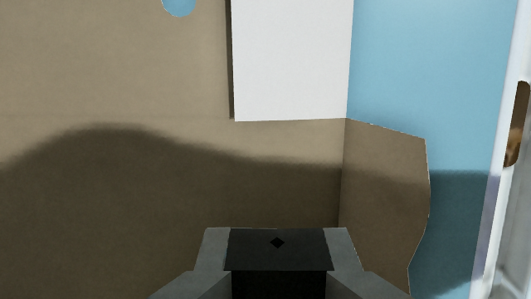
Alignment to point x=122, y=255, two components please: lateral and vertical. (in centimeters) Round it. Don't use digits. left: five centimetres / down: three centimetres
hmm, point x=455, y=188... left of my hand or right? right
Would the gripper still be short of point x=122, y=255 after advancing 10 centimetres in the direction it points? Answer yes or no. no
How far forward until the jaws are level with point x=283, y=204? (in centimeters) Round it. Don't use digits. four centimetres
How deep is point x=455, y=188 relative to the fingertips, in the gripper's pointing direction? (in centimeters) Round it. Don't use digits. four centimetres
